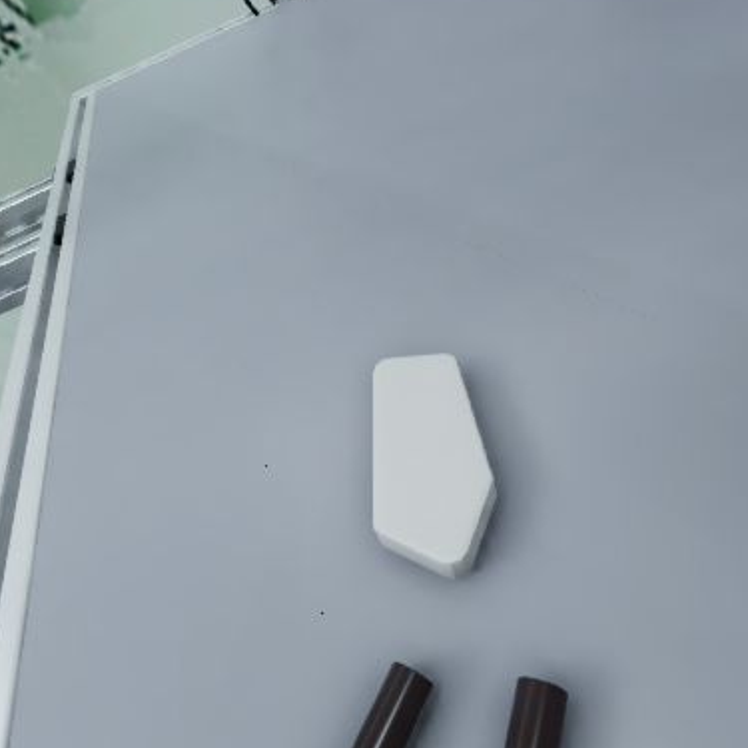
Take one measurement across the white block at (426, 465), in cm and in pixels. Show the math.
Real size ≈ 3.1 cm
Endpoints: (373, 465), (490, 465)
Size in the image = 490 - 373 = 117 px
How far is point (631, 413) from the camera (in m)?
0.148
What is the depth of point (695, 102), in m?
0.226
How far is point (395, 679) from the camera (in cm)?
11.4
